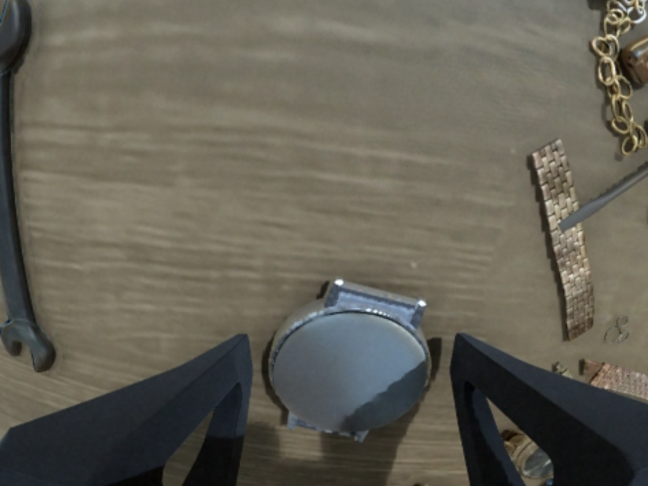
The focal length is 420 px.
Check whether the width of the silver round watch case at (x=377, y=381) is under 2cm. (yes/no)

no

Distance, the silver round watch case at (x=377, y=381) to the short gold chain at (x=611, y=78)? Report lengths in cm. Just the number.

10.8

What is the depth value of the silver watch case at (x=365, y=301)? Report lengths in cm. Just the number.

11.2

